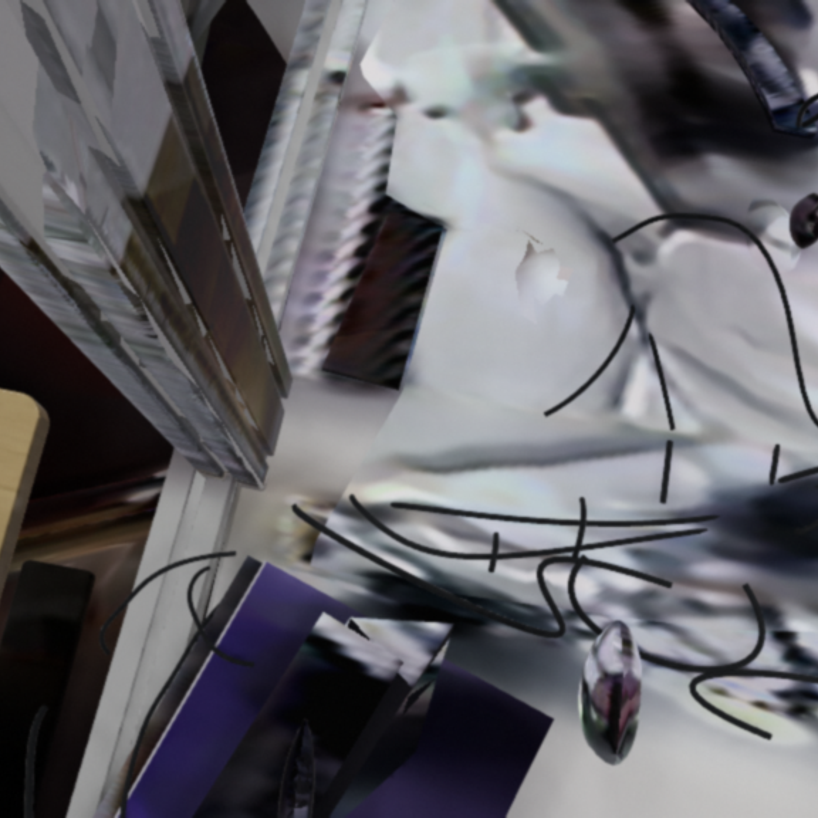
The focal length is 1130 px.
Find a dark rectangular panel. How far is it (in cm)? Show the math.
Pixel: (379, 340)
Edge pixels: (360, 380), (405, 216)
Size in the image = √((405 − 360)² + (380 − 216)²) = 170 px
Real size ≈ 11.4 cm
Depth = focal length × real size ÷ size in the image = 1130 × 11.4 ÷ 170 = 75.8 cm
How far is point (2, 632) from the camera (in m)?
1.296
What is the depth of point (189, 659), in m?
0.623
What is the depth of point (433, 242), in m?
0.730
